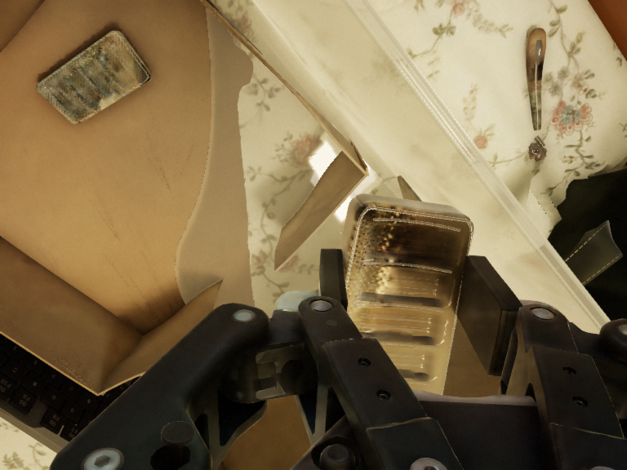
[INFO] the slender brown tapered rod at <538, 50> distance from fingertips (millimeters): 367
